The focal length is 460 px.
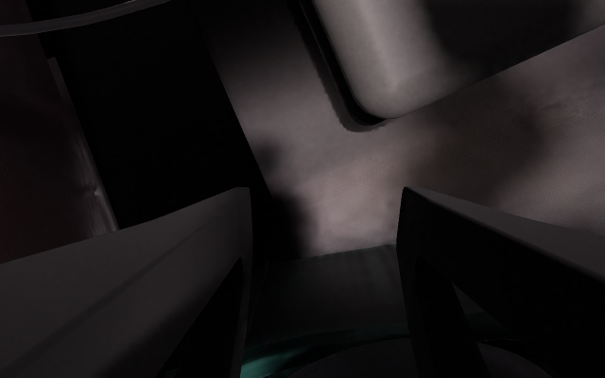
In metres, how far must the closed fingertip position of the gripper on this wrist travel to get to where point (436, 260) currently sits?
0.028

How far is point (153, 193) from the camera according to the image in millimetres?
645

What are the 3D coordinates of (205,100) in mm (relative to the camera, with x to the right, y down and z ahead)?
(-130, -119, 614)

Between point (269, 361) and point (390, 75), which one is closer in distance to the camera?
point (269, 361)

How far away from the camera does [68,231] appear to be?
47.8cm

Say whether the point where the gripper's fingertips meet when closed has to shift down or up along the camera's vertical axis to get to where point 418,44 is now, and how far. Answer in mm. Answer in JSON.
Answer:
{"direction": "up", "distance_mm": 137}

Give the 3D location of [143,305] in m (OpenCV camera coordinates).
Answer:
(-0.012, 0.009, 0.034)

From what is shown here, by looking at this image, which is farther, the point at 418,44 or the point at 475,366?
the point at 418,44

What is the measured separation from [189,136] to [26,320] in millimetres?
622

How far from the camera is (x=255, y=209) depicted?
0.652 metres

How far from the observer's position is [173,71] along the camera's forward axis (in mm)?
605

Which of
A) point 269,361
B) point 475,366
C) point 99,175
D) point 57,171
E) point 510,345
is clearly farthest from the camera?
point 510,345

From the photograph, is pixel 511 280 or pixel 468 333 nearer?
pixel 511 280

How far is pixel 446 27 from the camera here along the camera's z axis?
413 millimetres

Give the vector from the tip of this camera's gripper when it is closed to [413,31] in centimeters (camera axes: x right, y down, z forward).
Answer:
(9.6, -14.8, 32.5)

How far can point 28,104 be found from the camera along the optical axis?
461 mm

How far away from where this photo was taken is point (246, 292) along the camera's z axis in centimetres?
8.0

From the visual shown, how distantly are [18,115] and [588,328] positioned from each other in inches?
19.12

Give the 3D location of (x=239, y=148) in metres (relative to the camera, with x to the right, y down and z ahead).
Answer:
(-0.087, -0.055, 0.630)

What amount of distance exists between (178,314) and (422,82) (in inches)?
16.49

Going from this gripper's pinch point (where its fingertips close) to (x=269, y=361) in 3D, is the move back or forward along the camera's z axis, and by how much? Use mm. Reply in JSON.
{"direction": "forward", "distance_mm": 293}

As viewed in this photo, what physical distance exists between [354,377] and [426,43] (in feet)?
0.959

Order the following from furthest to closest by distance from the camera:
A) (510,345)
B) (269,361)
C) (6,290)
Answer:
(510,345)
(269,361)
(6,290)

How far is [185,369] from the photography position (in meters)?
0.067

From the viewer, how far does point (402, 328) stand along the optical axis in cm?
39.0

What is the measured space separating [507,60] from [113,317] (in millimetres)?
470

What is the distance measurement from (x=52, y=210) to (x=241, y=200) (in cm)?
43.8
